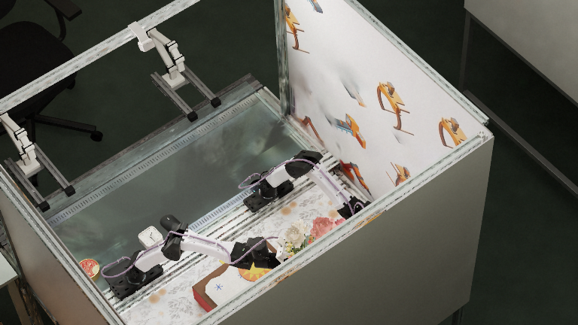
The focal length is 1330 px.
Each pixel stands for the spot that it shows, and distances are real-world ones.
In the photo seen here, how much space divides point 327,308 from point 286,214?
3.240 feet

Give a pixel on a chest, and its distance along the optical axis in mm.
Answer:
[210,305], 4760 mm

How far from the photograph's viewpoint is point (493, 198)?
601.7 centimetres

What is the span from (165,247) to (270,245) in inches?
18.72

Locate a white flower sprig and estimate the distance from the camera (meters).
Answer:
[297,233], 4.291 meters

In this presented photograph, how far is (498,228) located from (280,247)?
5.847 ft

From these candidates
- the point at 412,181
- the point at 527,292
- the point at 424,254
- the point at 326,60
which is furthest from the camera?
the point at 527,292

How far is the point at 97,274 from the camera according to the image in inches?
193.79

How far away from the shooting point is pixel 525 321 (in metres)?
5.63

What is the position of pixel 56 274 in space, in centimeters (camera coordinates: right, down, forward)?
(-75.1, 36.4, 430.9)

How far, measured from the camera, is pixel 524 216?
234.37 inches

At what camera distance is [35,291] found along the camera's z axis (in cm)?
489.9

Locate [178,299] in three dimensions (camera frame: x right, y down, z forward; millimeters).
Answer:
(-404, 501, 4882)

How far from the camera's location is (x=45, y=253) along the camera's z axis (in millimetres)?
4275

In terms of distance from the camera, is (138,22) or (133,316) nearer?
(138,22)

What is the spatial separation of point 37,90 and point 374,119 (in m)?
1.23

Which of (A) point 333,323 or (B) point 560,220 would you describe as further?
(B) point 560,220

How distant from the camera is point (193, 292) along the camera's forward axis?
483.3 centimetres

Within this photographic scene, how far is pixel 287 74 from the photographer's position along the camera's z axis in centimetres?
518.5
